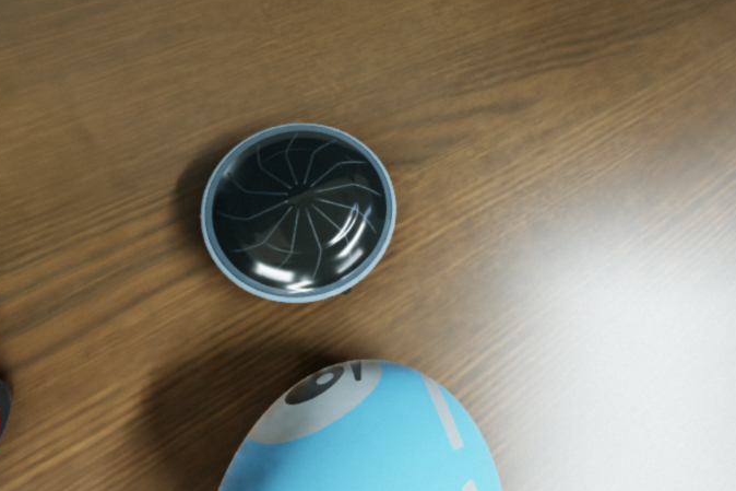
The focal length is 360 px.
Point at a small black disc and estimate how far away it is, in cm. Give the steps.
Pixel: (268, 209)
Endpoints: (201, 213), (395, 213)
Size in the image = 395 − 201 = 194 px
Physical size ≈ 5.2 cm
Distance = focal length × physical size / size in the image = 360 × 5.2 / 194 = 9.6 cm
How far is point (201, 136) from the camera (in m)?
0.129
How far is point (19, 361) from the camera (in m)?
0.100
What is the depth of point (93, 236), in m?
0.113
